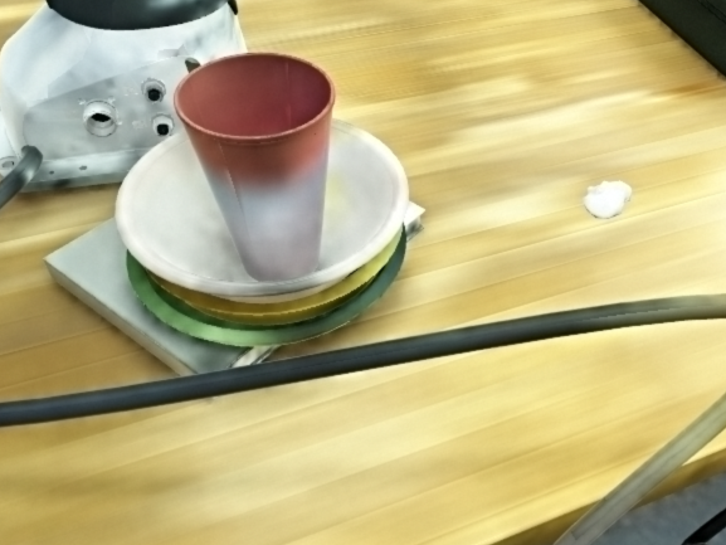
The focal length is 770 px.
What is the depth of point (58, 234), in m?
0.559
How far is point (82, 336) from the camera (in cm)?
49.7
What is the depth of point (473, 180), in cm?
63.7
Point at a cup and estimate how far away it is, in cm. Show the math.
Location: (266, 212)
Edge pixels: (235, 54), (320, 249)
Size in the image = √((320 - 235)² + (249 - 54)²) = 213 px
Physical size ≈ 12.7 cm
Depth = focal length · physical size / size in the image = 770 · 12.7 / 213 = 45.9 cm
